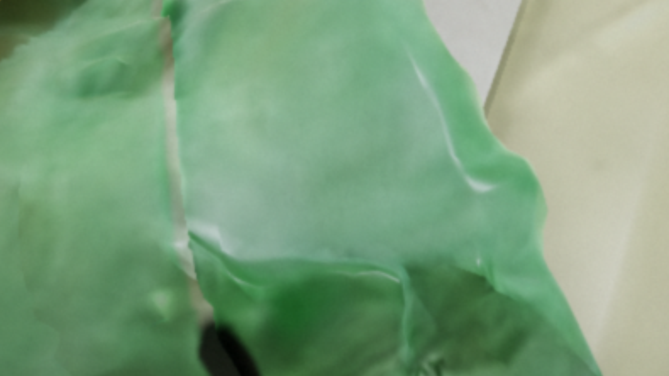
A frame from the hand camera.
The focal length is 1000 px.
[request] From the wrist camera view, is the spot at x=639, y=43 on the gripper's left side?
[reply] No.
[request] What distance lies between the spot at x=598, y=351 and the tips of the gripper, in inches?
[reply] 1.9 inches.
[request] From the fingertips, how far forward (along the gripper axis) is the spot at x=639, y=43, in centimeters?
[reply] 4.7 centimeters.
